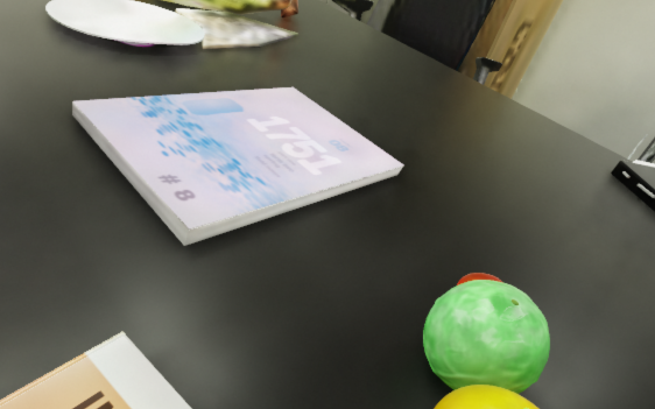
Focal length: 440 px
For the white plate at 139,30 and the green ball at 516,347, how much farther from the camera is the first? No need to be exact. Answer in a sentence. Behind the green ball at 516,347, at a greater camera distance, sits the white plate at 139,30, by 42 cm.
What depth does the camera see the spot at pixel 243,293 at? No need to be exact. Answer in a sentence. From the viewpoint of this photo, the spot at pixel 243,293 is 32 cm away.
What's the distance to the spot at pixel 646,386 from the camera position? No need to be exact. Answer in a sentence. From the lens, the spot at pixel 646,386 is about 35 cm away.
